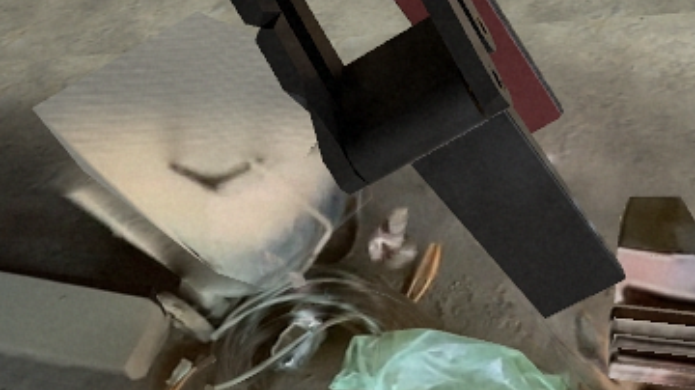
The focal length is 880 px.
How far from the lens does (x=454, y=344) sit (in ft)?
4.785

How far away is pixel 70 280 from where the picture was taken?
5.601ft

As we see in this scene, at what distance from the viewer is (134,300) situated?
165.3 centimetres

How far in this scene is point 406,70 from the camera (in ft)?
0.513

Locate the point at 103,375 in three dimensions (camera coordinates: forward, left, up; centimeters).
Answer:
(158.6, 40.4, -30.2)

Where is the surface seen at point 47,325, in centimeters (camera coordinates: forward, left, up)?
(164.8, 51.5, -22.4)

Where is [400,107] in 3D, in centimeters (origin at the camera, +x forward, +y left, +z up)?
(14.9, -0.9, 1.5)

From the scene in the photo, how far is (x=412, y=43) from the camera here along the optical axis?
0.162 meters

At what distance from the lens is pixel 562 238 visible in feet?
0.643

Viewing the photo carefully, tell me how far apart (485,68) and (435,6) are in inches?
0.52

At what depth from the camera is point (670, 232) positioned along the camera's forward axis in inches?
13.28

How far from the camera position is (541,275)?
20.4 cm

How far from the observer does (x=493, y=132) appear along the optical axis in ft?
0.573
